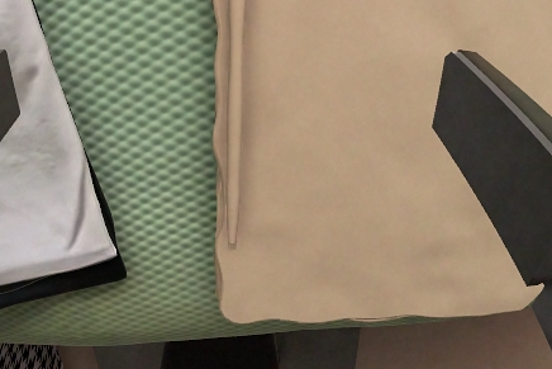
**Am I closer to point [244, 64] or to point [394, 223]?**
point [244, 64]

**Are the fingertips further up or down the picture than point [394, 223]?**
up

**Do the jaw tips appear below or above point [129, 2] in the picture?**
below

